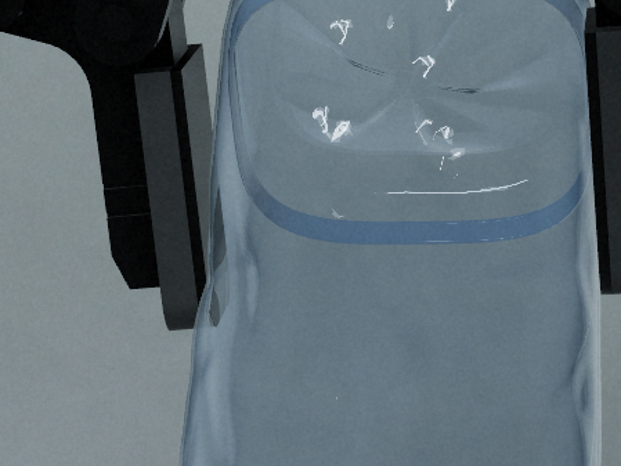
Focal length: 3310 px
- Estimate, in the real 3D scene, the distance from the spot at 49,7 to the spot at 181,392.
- 8.0 inches
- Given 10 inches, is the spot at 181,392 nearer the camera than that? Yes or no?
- no
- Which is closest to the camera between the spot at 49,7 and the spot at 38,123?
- the spot at 49,7
